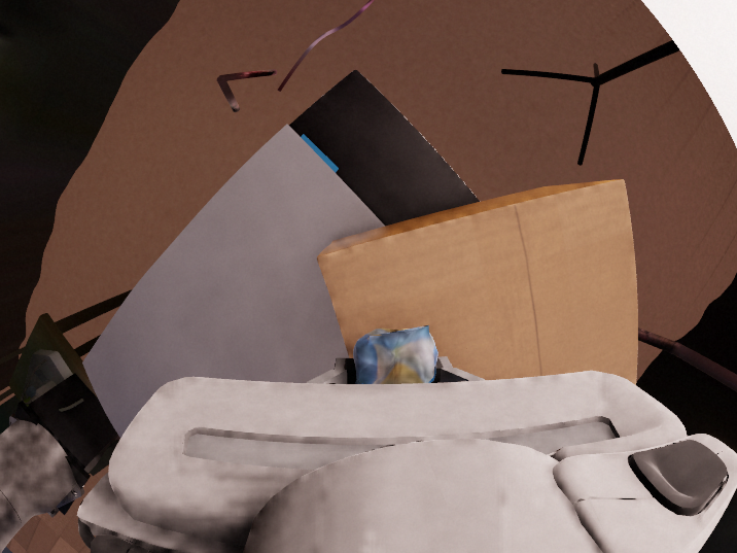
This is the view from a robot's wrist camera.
**Question:** At what distance from the camera does the spot at pixel (395, 307) appear?
**Answer:** The distance between the lens and the spot at pixel (395, 307) is 0.215 metres.

**Question:** Judging from the image, how far is the spot at pixel (395, 307) from the spot at pixel (28, 438)?
**Answer:** The estimated distance from the spot at pixel (28, 438) to the spot at pixel (395, 307) is 0.606 metres.

**Question:** the spot at pixel (418, 172) further from lens than the spot at pixel (220, 512)
**Answer:** Yes.

**Question:** Tell me the distance from the viewpoint to the spot at pixel (220, 236).
**Answer:** From the lens, the spot at pixel (220, 236) is about 0.331 metres away.

**Question:** Please verify whether the lens is less than 0.9 metres from the spot at pixel (81, 481).
**Answer:** Yes.

**Question:** How far off is the spot at pixel (418, 172) from the spot at pixel (81, 481)?
**Answer:** Taking depth into account, the spot at pixel (81, 481) and the spot at pixel (418, 172) are 0.670 metres apart.

**Question:** What's the camera depth reading for the spot at pixel (28, 438)?
**Answer:** The spot at pixel (28, 438) lies at roughly 0.343 metres from the camera.

